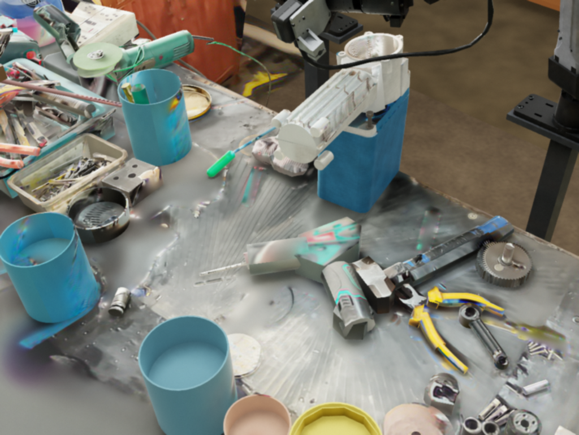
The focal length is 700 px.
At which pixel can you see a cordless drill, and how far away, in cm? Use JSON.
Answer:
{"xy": [335, 240], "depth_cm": 102.9}

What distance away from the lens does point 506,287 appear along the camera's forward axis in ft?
3.287

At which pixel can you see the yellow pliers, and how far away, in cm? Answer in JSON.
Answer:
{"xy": [415, 304], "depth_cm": 97.5}

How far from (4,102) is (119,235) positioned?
1.373 ft

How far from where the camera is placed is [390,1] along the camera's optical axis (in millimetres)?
855

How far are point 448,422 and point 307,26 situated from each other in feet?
1.689

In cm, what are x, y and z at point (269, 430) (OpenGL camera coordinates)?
(-2.3, -24.7, -81.2)

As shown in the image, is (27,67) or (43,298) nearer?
(43,298)

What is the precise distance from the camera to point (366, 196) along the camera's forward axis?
1.101 m

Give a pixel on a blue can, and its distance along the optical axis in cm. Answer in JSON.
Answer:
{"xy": [56, 252], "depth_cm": 99.6}

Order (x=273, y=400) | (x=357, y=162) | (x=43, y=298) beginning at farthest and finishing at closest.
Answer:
(x=357, y=162) → (x=43, y=298) → (x=273, y=400)

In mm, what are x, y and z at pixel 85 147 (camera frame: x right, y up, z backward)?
(-362, 124, -1234)

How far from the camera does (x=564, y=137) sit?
123.0 cm

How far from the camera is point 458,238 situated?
104.9 centimetres

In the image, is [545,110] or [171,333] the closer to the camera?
[171,333]

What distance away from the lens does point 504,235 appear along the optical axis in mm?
1061

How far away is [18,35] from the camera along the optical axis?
1.454 metres

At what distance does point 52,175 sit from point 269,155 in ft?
1.238

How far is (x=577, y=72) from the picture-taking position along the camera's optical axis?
1.117 m

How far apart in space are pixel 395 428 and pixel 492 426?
0.115 m
